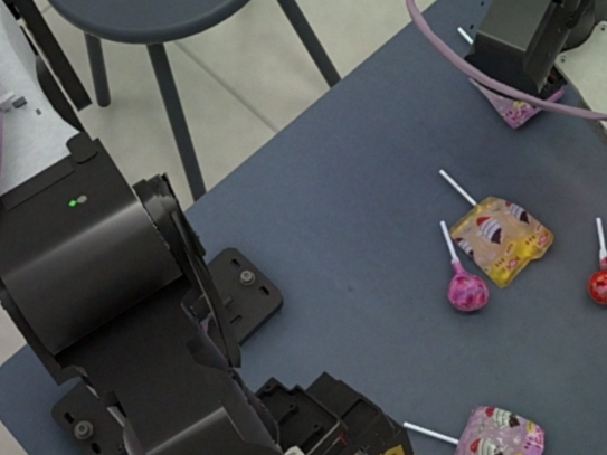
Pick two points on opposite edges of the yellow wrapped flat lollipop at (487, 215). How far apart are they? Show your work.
Actual size ≈ 5.4 cm
Endpoints: (459, 244), (504, 200)
Apparent size = sqrt((504 - 459)^2 + (244 - 200)^2) = 63 px
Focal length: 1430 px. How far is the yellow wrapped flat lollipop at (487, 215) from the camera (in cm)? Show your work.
Depth = focal length * actual size / apparent size = 1430 * 5.4 / 63 = 122.6 cm
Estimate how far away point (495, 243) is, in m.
1.167
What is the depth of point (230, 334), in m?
0.621
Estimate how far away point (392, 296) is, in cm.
116.4
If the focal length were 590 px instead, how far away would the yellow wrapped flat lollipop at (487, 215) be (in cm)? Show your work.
Depth = focal length * actual size / apparent size = 590 * 5.4 / 63 = 50.6 cm
